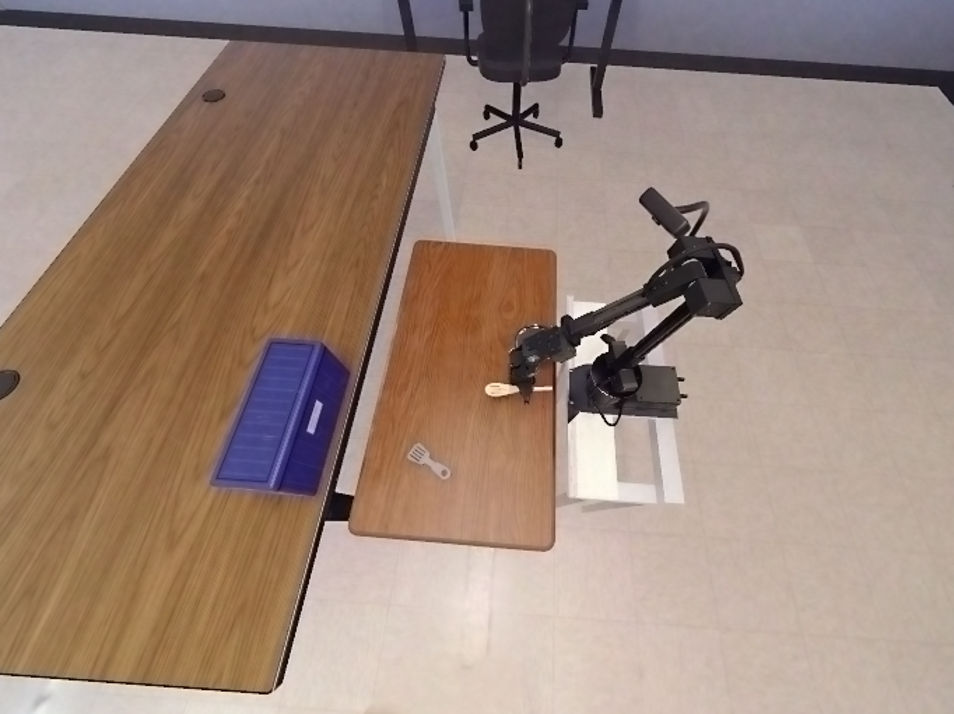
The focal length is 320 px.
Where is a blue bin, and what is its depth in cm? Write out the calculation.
Location: (272, 440)
Edges: (261, 492), (305, 339)
Apparent span = √((305 − 261)² + (492 − 339)²) = 159 px
True span ≈ 23.6 cm
Distance from the camera = focal length × true span / apparent span = 320 × 23.6 / 159 = 47.5 cm
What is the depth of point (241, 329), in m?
0.667
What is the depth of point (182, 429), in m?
0.582
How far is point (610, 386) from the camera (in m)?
0.653
